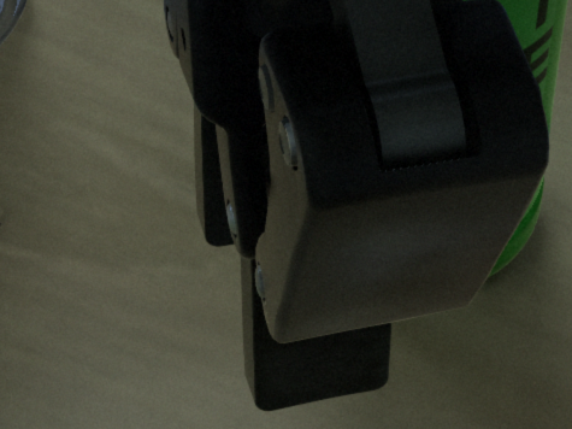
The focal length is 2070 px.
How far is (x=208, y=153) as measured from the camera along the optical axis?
328mm

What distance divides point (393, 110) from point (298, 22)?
36 mm

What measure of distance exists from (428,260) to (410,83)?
0.101ft

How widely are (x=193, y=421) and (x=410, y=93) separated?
33.1cm

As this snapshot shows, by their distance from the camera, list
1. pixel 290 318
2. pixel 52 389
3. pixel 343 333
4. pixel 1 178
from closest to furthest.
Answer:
pixel 290 318
pixel 343 333
pixel 52 389
pixel 1 178

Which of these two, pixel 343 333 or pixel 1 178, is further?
pixel 1 178

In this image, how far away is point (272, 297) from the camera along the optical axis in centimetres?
26.1

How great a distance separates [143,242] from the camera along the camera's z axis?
582 millimetres

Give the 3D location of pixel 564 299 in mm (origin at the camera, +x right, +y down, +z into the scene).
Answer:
(76, 23, 570)

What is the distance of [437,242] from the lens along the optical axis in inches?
9.55

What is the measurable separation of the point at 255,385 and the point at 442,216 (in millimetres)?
88

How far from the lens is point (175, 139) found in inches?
23.86

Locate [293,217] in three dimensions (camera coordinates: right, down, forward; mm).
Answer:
(1, 0, 233)

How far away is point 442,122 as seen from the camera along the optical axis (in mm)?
223

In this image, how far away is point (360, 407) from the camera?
0.548m

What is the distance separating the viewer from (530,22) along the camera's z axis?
1.616 ft

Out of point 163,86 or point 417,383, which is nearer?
point 417,383

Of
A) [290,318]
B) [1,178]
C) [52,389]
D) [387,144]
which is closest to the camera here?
[387,144]

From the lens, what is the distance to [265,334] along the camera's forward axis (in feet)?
1.006

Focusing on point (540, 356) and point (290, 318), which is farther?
point (540, 356)

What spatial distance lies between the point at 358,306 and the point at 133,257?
1.060 feet

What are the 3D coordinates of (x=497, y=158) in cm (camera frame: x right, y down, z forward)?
(2.3, -0.6, 22.4)
